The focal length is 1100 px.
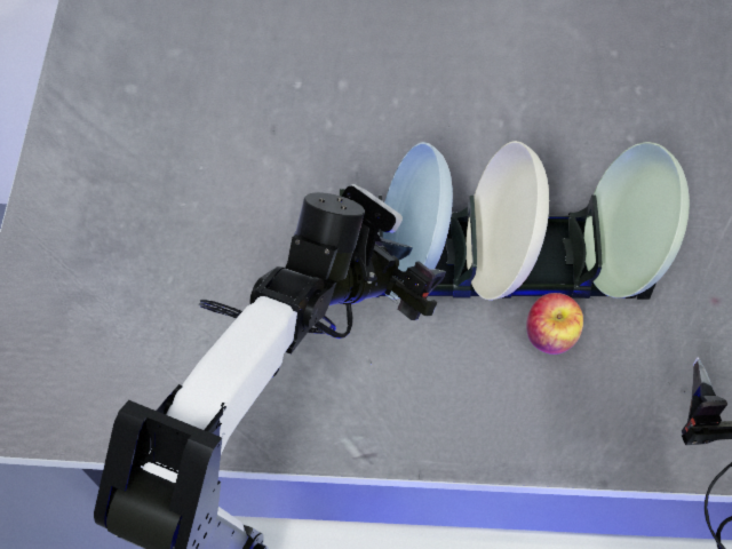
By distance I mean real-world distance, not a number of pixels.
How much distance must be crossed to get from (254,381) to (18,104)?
1269 mm

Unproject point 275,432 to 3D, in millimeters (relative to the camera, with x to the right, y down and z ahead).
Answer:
(-111, 193, 1337)

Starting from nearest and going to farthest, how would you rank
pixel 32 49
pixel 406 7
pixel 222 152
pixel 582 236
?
pixel 582 236
pixel 222 152
pixel 406 7
pixel 32 49

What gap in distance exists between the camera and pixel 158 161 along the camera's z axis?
59.86 inches

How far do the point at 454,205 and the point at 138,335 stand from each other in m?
0.448

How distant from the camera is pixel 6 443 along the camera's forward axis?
134.6 centimetres

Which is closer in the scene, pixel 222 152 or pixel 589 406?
pixel 589 406

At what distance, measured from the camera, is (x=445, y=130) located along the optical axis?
1.523 m

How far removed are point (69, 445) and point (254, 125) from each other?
507mm

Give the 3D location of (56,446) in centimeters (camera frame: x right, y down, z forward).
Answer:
(-37.8, 21.0, 134.1)

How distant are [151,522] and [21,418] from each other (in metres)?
0.547

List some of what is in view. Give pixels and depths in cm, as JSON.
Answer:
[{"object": "green plate", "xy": [649, 216], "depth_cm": 134.2}, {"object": "cream plate", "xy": [523, 211], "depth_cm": 133.9}, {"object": "red apple", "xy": [561, 315], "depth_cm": 132.5}]

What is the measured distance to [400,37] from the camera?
5.246 feet

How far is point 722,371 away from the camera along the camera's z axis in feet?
4.421

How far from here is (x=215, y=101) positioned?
5.125ft

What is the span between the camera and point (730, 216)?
1443 mm

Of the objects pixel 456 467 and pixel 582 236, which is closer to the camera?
pixel 456 467

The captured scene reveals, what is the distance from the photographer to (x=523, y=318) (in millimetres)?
1391
